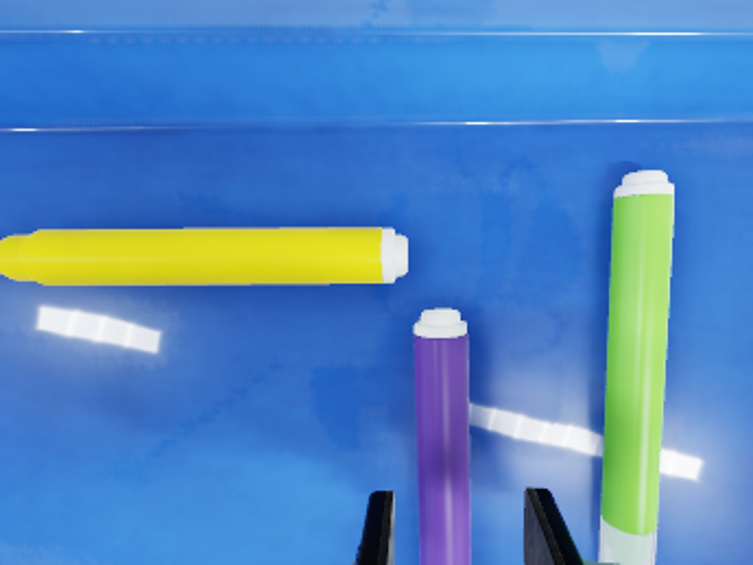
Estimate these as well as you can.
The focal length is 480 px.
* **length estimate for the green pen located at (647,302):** 10 cm
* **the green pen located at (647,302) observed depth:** 13 cm
